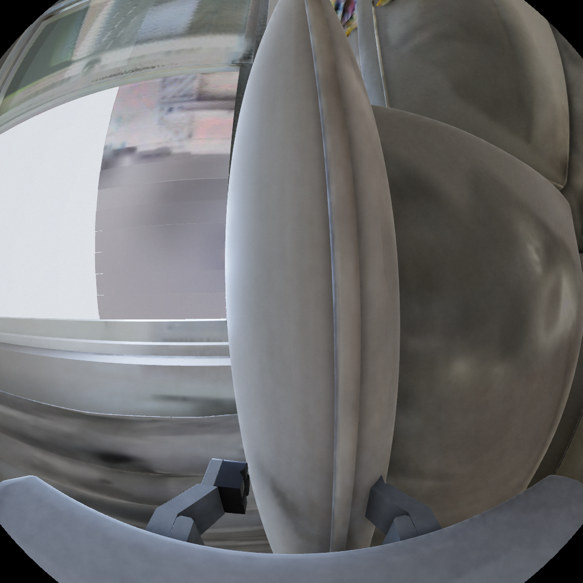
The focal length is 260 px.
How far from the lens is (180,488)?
1.472 ft

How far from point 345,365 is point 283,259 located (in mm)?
30

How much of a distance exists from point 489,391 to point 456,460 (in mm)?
67

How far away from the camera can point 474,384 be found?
0.15 m

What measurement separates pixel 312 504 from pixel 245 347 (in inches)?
2.42

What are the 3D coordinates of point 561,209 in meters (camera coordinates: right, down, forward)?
(0.336, -0.102, 0.180)

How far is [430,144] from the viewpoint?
0.580ft

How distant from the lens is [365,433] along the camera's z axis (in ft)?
0.21

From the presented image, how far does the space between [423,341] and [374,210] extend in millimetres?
147

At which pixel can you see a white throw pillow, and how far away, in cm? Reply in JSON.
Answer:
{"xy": [310, 384], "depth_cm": 6.2}

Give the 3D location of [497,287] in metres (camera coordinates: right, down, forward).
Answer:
(0.157, -0.003, 0.152)

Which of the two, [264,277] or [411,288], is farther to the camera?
[411,288]

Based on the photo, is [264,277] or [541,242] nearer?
[264,277]

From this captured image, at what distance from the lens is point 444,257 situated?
16.7 centimetres

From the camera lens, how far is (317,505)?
6.5 centimetres

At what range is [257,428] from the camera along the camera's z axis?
0.283 feet

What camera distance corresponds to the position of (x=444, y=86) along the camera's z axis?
0.690 ft

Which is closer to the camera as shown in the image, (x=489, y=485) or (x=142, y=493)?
(x=489, y=485)
